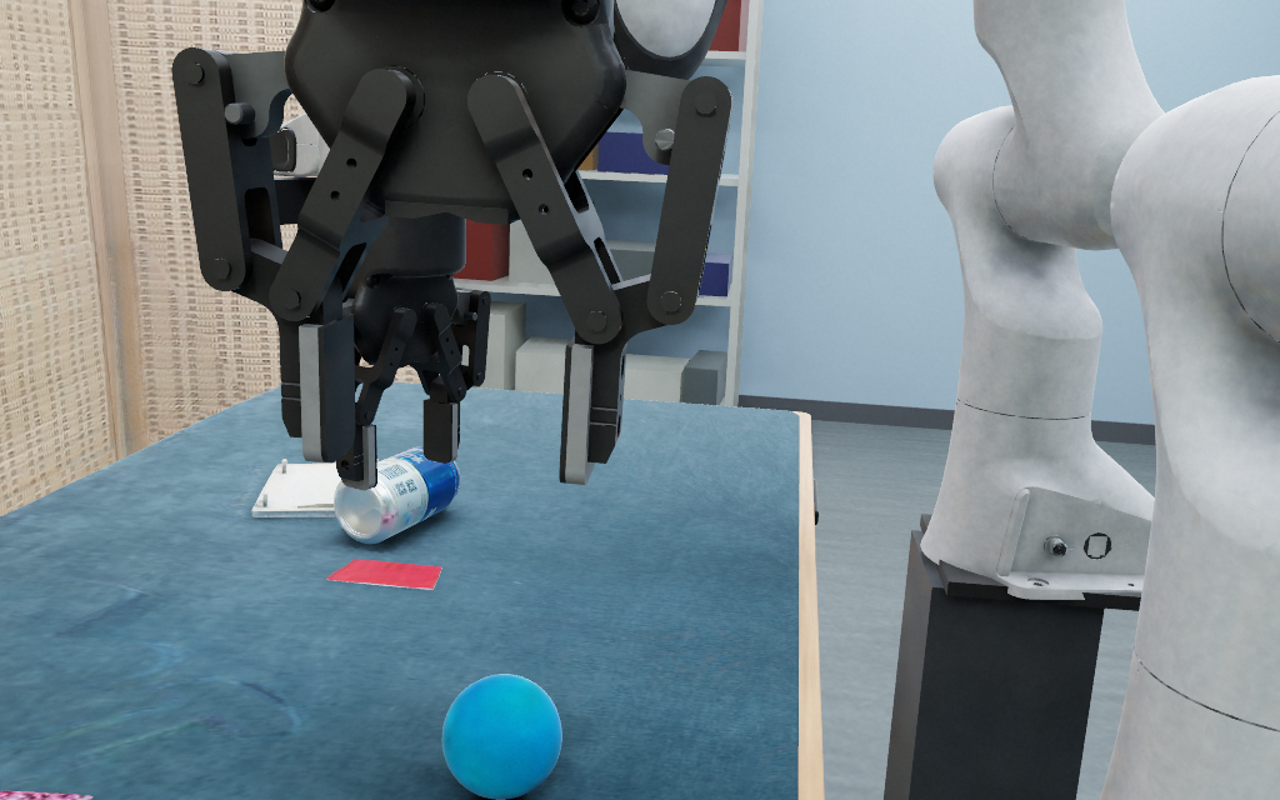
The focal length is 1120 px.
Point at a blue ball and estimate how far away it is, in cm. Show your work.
Location: (509, 714)
Edges: (442, 736), (562, 736)
Size in pixels = 562 − 442 = 120 px
True size ≈ 6.4 cm
Depth = focal length × true size / size in pixels = 1120 × 6.4 / 120 = 59.7 cm
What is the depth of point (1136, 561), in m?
0.928
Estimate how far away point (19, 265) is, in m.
1.427
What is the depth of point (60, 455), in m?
1.538
